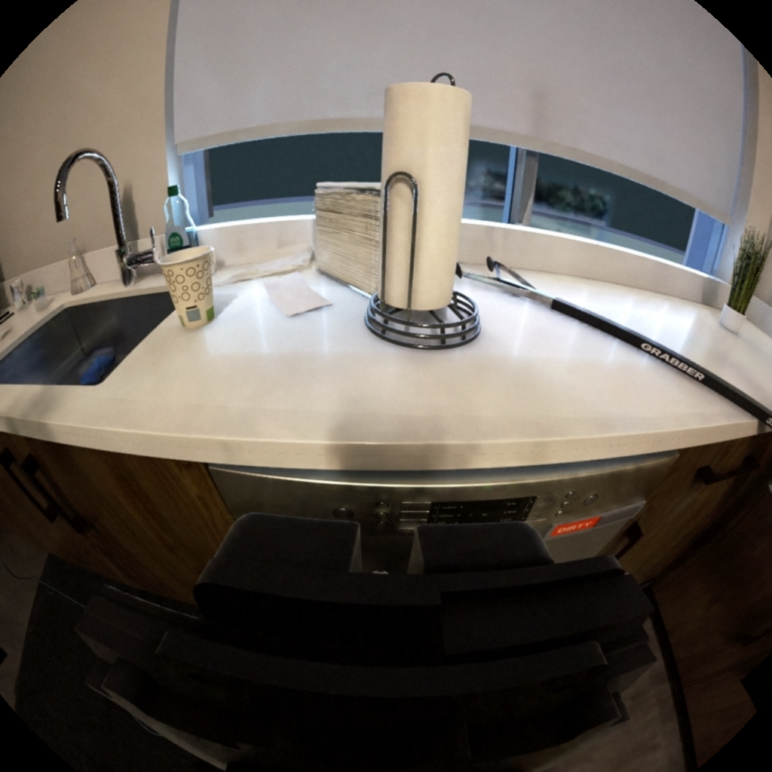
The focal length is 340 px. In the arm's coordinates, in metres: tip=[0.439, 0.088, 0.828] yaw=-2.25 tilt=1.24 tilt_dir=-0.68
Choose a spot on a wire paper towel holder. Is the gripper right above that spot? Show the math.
Wire paper towel holder: pixel (419, 325)
Spot straight below the gripper: (375, 686)
Error right in the image ≈ 0.040 m
Error up in the image ≈ 0.315 m
Image right, in the arm's axes = (cos(yaw), sin(yaw)) = (cos(-2.25), sin(-2.25)) = (-0.628, -0.778)
Image up, in the arm's axes = (-sin(yaw), cos(yaw)) = (0.778, -0.628)
Move = error right × image right + error up × image up = 0.040 × (-0.628, -0.778) + 0.315 × (0.778, -0.628) = (0.220, -0.229) m
Goal = tip + move = (0.439, 0.088) + (0.220, -0.229) = (0.659, -0.141) m
Distance to move = √(0.220² + (-0.229)²) = 0.318 m
Lined up (within 0.02 m)? 0.318 ≥ 0.02, so no
